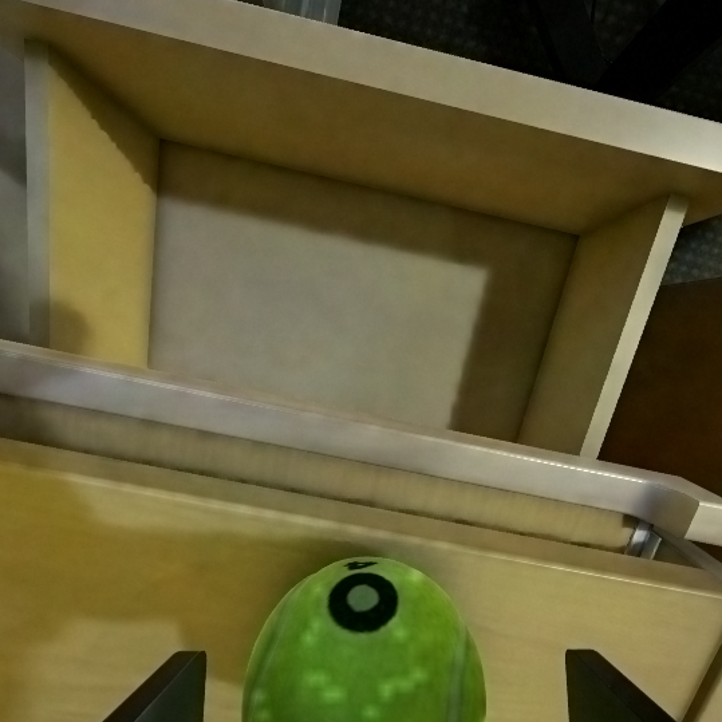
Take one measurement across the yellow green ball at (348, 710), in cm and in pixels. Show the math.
True size ~ 5.9 cm
Edges: (241, 710), (486, 710)
Apparent size = 486 - 241 = 245 px
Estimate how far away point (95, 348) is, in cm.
23.8
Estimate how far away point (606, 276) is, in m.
0.23
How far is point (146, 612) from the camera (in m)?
0.14
